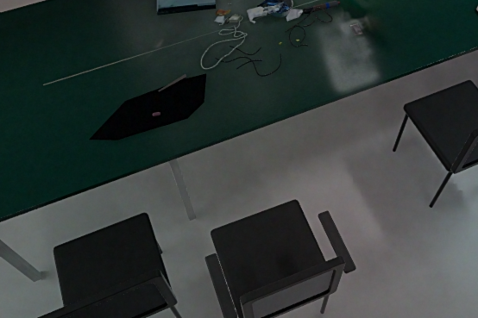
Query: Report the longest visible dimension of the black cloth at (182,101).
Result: 0.49 m.
